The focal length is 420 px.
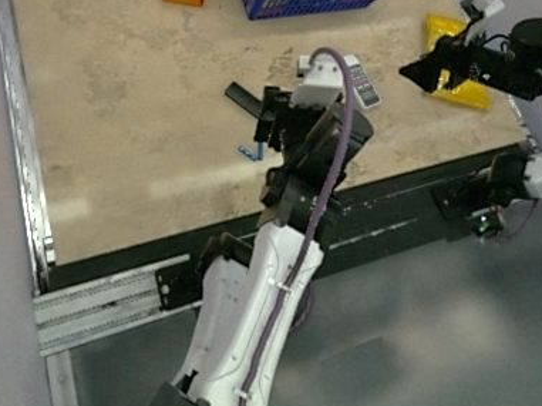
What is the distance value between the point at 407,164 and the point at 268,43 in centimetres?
40.9

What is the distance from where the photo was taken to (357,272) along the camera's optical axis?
86.9cm

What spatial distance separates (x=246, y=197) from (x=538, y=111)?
2.644ft

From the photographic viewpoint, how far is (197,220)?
78.0cm

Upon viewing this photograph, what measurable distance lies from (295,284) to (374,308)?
0.474 m

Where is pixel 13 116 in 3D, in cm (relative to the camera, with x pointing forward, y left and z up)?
(72.8, 50.9, 16.9)

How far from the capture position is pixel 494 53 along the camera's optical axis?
26.56 inches

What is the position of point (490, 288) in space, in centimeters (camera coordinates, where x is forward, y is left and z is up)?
(96.7, -42.6, -15.6)

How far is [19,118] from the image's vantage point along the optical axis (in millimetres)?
732

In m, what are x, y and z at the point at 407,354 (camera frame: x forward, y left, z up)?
(0.872, -0.234, -0.261)

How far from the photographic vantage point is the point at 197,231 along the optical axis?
2.590ft

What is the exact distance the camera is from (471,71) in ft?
2.273

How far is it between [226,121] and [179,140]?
108 mm

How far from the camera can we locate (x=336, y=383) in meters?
0.812

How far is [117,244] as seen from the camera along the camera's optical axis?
28.38 inches

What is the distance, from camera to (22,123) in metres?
0.732

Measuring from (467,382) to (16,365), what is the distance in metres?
0.780
